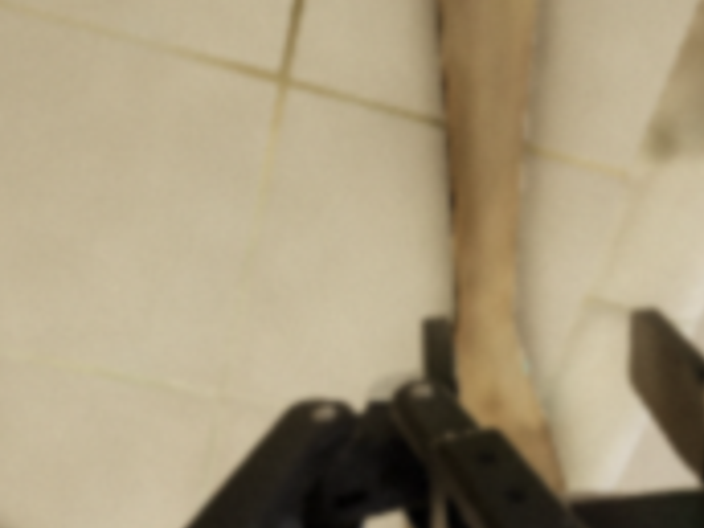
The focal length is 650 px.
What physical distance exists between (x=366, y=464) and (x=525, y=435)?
125 mm

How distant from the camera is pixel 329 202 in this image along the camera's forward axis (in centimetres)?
20.2

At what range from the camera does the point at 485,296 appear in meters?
0.203

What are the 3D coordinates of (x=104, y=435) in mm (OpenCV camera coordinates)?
(-85, 61, 245)

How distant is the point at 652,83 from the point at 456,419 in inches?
4.93

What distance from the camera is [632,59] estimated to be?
0.177 metres

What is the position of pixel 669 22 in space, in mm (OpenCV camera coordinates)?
(91, -68, 172)

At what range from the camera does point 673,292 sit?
0.204 m

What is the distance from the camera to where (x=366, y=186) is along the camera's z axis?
19.9 centimetres

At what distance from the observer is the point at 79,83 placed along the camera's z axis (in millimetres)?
192

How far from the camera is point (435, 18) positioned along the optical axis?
177 mm

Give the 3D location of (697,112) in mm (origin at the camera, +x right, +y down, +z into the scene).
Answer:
(104, -45, 181)

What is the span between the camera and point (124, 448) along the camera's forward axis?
0.811 ft

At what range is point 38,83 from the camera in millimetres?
193

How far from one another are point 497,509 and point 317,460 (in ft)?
0.114
